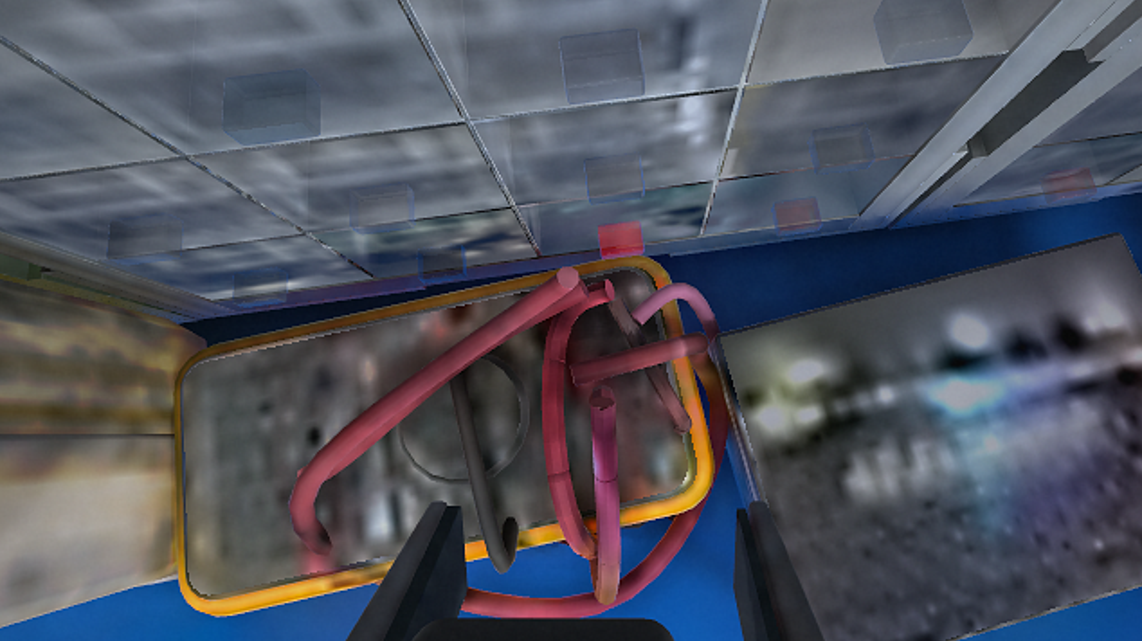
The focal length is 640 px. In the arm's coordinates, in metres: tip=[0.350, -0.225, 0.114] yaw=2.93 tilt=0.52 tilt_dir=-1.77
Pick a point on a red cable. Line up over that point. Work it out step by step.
Red cable: at (568, 514)
Where the gripper would land: (609, 519)
Offset right in the image ≈ -0.012 m
Offset up in the image ≈ 0.003 m
Image right, in the arm's axes = (cos(yaw), sin(yaw)) = (cos(2.93), sin(2.93)) = (-0.978, 0.210)
Image up, in the arm's axes = (-sin(yaw), cos(yaw)) = (-0.210, -0.978)
Move = offset right × image right + offset up × image up = -0.012 × (-0.978, 0.210) + 0.003 × (-0.210, -0.978) = (0.011, -0.005) m
Goal = tip + move = (0.350, -0.225) + (0.011, -0.005) = (0.361, -0.230) m
Distance to move = √(0.011² + (-0.005)²) = 0.012 m
Lined up before moving (within 0.02 m)? 0.012 < 0.02, so yes
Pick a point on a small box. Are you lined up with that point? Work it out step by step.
Small box: at (1065, 415)
Where the gripper would land: (609, 519)
Offset right in the image ≈ 0.140 m
Offset up in the image ≈ 0.031 m
Image right, in the arm's axes = (cos(yaw), sin(yaw)) = (cos(2.93), sin(2.93)) = (-0.978, 0.210)
Image up, in the arm's axes = (-sin(yaw), cos(yaw)) = (-0.210, -0.978)
Move = offset right × image right + offset up × image up = 0.140 × (-0.978, 0.210) + 0.031 × (-0.210, -0.978) = (-0.143, -0.001) m
Goal = tip + move = (0.350, -0.225) + (-0.143, -0.001) = (0.207, -0.226) m
Distance to move = √((-0.143)² + (-0.001)²) = 0.143 m
Lined up (within 0.02 m)? 0.143 ≥ 0.02, so no
